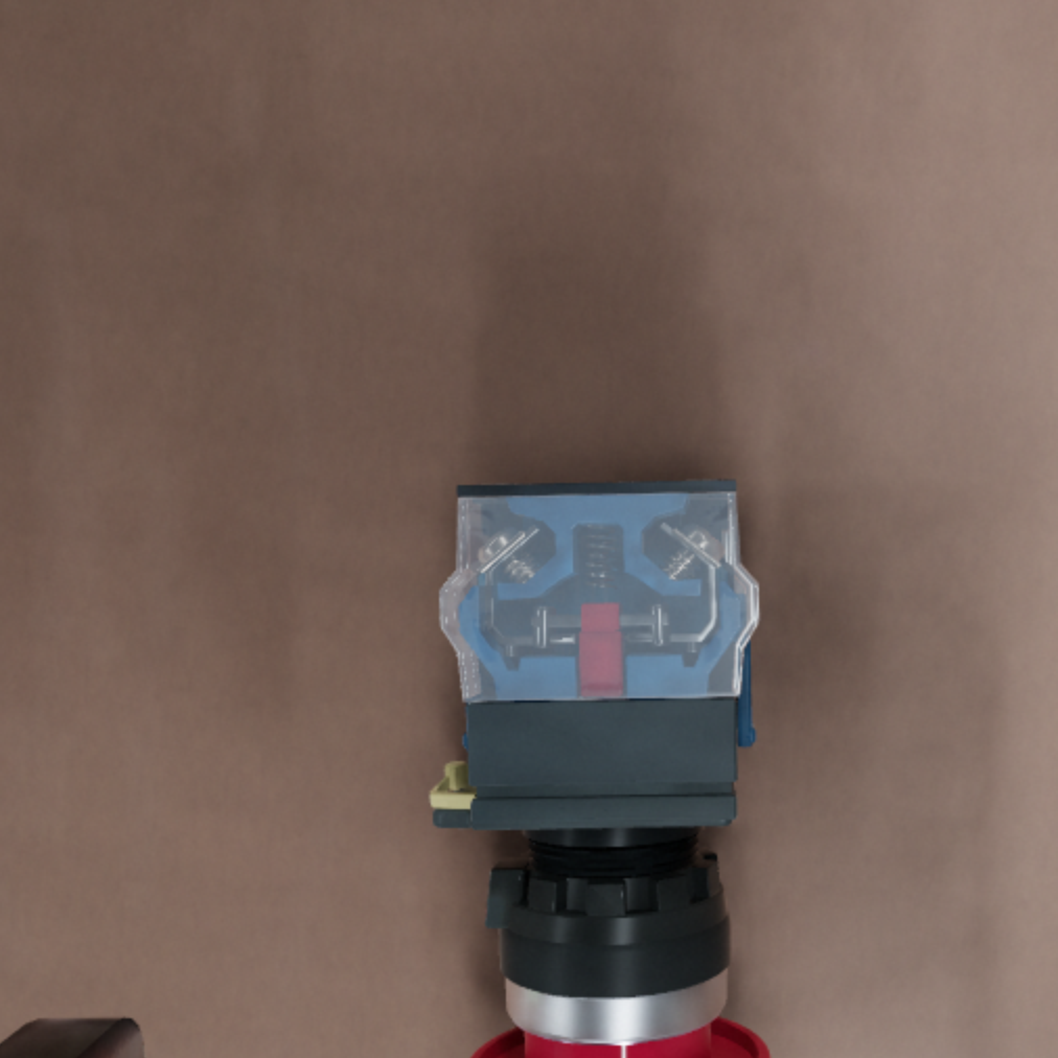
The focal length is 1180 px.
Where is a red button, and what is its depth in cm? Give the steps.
Pixel: (634, 935)
Endpoints: (433, 819), (737, 811)
Size in the image = √((737 - 433)² + (819 - 811)²) = 304 px
True size ≈ 3.6 cm
Distance from the camera = focal length × true size / size in the image = 1180 × 3.6 / 304 = 14.0 cm
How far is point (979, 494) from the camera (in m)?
0.164
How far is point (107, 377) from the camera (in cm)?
16.3
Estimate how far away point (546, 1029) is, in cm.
14.0
